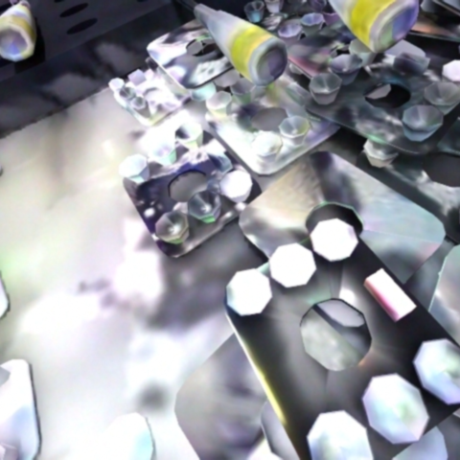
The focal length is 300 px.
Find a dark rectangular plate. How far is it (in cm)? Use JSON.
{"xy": [393, 387], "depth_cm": 5.5}
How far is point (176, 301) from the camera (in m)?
0.087
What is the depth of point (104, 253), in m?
0.100
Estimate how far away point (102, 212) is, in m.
0.109
